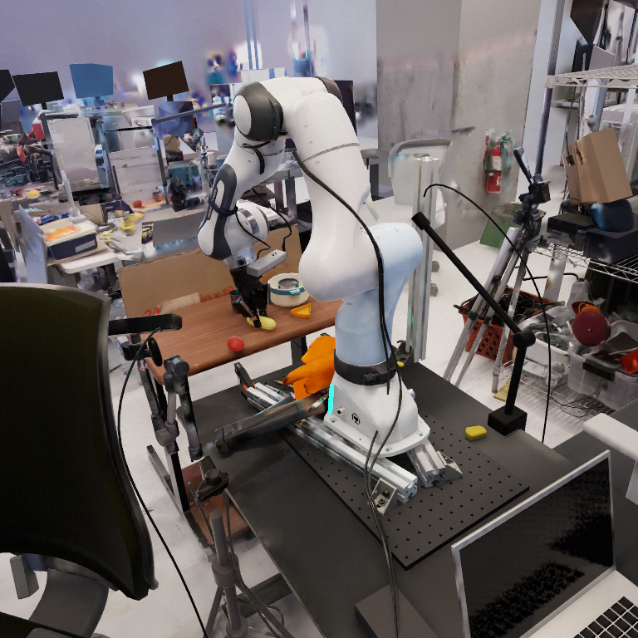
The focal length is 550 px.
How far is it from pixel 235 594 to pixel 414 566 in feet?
1.80

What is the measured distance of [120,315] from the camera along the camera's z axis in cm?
183.2

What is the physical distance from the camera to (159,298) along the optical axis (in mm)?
1646

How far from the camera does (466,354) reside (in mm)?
2789

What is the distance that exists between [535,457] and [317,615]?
54.6cm

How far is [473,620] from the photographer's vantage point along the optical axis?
2.316ft

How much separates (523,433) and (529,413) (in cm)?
126.7

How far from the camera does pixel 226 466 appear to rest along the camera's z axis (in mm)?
1124

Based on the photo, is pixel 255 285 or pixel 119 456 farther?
pixel 255 285

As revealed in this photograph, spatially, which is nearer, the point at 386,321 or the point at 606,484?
the point at 606,484

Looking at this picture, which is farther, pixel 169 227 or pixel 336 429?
pixel 169 227

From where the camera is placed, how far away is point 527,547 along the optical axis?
741mm

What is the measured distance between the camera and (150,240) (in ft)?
7.86

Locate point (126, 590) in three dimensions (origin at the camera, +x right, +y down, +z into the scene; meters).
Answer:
(-0.379, 0.535, 1.085)

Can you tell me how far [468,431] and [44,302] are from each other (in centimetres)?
87.3

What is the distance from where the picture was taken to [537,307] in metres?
2.59

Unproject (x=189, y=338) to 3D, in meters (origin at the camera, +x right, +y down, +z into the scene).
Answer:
(-0.355, 0.054, 1.512)
